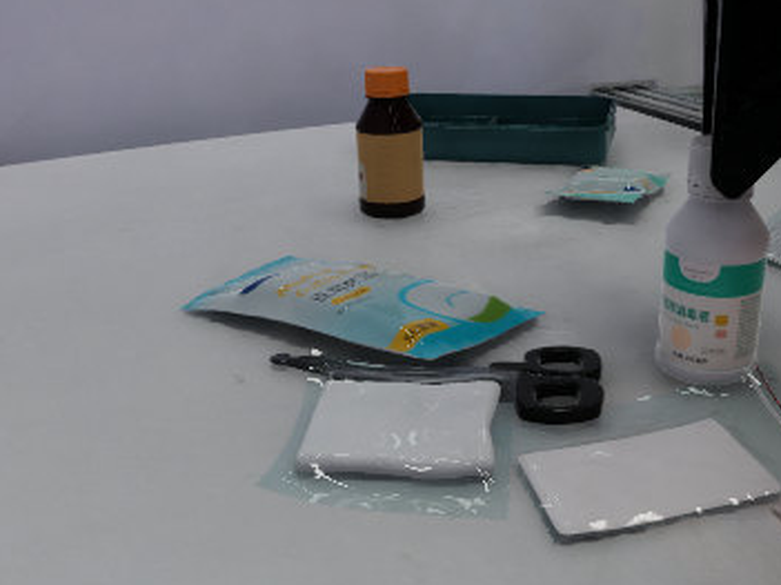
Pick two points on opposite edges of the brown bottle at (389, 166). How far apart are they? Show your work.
True span ≈ 8.0 cm
Edge pixels: (387, 98), (392, 219)
Span in the image = sqrt((392 - 387)^2 + (219 - 98)^2) = 121 px
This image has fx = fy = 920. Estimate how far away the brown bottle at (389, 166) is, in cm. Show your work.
Depth = focal length * true span / span in the image = 920 * 8.0 / 121 = 60.8 cm
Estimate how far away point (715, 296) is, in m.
0.35
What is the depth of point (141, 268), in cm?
54.5
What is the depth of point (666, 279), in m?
0.37
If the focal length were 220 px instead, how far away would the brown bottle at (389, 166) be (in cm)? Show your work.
Depth = focal length * true span / span in the image = 220 * 8.0 / 121 = 14.5 cm
